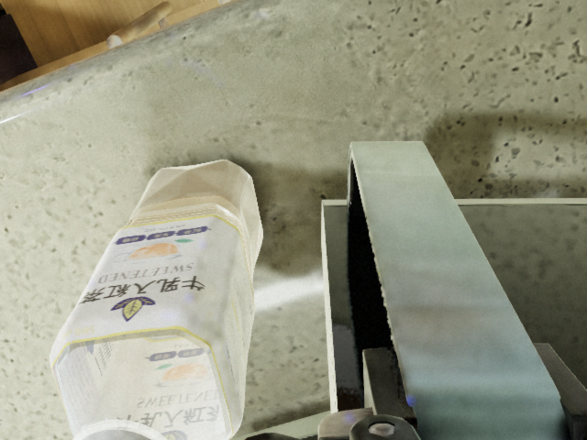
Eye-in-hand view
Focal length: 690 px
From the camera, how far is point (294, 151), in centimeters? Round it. 37 cm
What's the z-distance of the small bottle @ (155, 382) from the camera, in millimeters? 209 mm
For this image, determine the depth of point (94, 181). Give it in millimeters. 374 mm
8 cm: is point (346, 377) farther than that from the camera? yes
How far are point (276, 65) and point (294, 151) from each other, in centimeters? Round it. 5 cm
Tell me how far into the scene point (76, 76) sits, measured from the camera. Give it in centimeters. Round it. 35 cm
